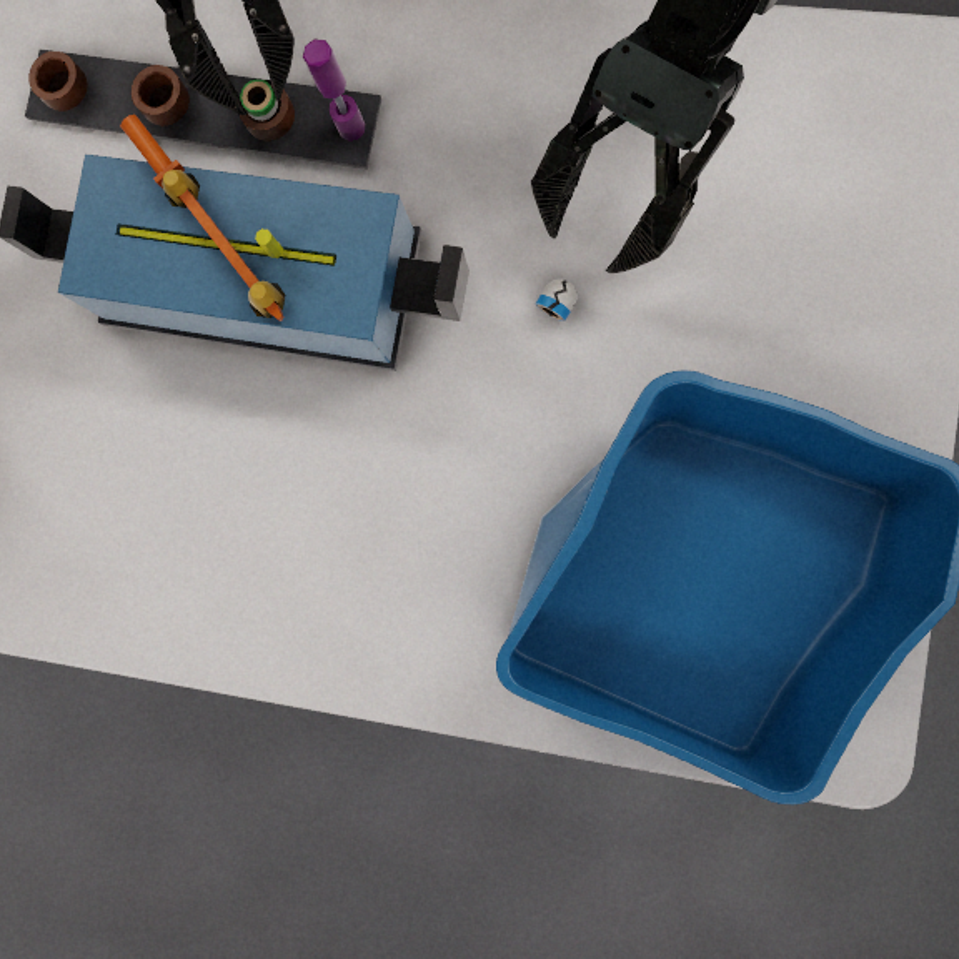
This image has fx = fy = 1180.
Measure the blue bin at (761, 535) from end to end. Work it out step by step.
True span ≈ 25.5 cm
Edges: (556, 504), (910, 651)
Span in the image = √((910 - 556)² + (651 - 504)²) = 383 px
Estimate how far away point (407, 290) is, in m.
0.887
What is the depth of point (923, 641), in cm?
86.2
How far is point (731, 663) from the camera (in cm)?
87.9
